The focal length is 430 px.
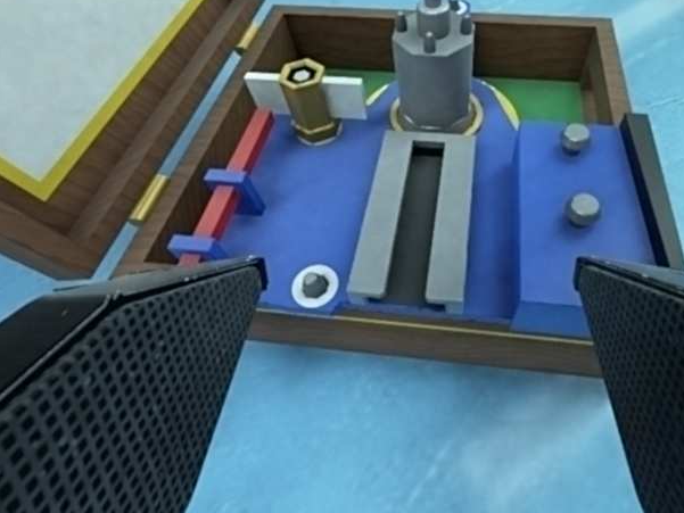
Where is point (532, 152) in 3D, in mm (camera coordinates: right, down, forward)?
(55, -30, 110)

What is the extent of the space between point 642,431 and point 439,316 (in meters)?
0.073

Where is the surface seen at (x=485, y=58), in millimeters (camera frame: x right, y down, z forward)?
(73, -99, 192)

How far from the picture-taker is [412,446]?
0.478ft

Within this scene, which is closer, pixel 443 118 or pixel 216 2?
pixel 443 118

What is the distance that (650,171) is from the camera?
93mm

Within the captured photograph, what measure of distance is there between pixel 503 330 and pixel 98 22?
0.163 meters

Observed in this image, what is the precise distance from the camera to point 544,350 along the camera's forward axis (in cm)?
12.4

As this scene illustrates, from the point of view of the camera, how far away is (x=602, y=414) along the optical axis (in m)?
0.134

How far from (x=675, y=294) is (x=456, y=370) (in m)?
0.121

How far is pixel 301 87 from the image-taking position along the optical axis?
132 mm

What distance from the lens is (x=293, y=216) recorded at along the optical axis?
139mm

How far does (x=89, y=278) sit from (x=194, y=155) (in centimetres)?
5.1

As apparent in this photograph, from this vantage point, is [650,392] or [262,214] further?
[262,214]

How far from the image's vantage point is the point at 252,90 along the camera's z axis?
0.146 meters

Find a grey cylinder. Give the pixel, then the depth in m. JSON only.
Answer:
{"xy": [421, 85], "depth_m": 0.125}

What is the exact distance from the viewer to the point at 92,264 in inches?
5.74
